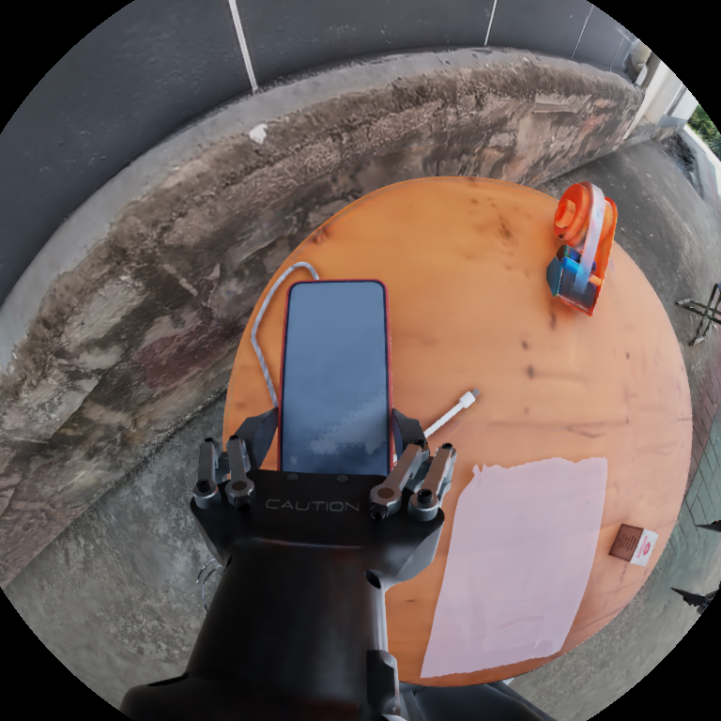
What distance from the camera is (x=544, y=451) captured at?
0.813 feet

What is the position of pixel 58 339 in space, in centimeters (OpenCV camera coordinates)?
(-50.5, -3.5, 30.3)

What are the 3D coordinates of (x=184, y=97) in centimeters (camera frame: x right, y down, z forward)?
(-25.8, -38.7, 24.9)

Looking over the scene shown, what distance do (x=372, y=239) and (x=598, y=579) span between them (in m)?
0.503

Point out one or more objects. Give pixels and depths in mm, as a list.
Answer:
- orange tape dispenser (583, 214): 238 mm
- pale pink sheet (543, 530): 224 mm
- light grey charging cable (273, 290): 286 mm
- folding metal stand (692, 343): 838 mm

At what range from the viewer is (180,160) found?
302mm

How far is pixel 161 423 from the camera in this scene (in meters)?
0.720

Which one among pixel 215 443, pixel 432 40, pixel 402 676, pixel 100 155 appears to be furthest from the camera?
pixel 432 40

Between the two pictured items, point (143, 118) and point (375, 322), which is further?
point (143, 118)

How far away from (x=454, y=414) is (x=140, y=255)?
18.71 inches

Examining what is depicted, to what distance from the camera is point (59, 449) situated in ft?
1.440

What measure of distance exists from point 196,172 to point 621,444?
67.4 cm

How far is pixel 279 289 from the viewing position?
290 mm

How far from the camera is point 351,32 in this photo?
0.908ft

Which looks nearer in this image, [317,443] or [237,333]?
[317,443]

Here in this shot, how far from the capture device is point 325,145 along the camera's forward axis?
0.391m

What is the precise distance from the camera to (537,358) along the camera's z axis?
0.272 m

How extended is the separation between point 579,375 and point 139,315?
0.663 metres
